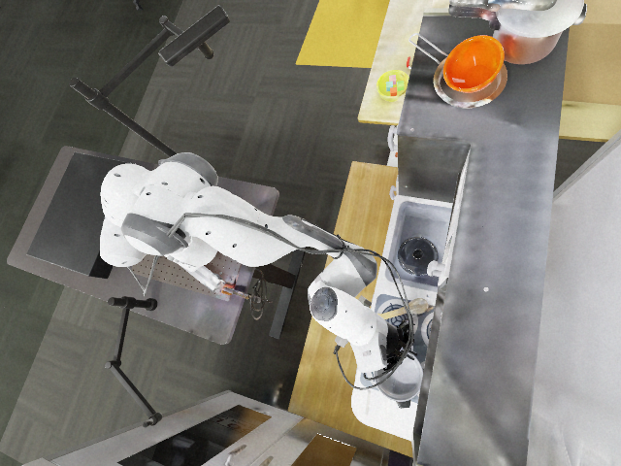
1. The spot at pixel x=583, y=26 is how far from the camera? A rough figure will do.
Around 86 cm
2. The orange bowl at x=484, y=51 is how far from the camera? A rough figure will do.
Around 63 cm
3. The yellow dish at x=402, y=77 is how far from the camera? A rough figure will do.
Around 129 cm
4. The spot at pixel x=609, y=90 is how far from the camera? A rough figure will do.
Around 102 cm
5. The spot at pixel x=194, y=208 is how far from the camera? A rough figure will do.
Around 59 cm
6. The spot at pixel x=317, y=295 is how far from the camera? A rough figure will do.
Around 67 cm
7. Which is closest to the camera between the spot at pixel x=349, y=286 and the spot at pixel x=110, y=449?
The spot at pixel x=349, y=286
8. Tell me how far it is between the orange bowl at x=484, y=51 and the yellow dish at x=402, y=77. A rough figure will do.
Around 72 cm
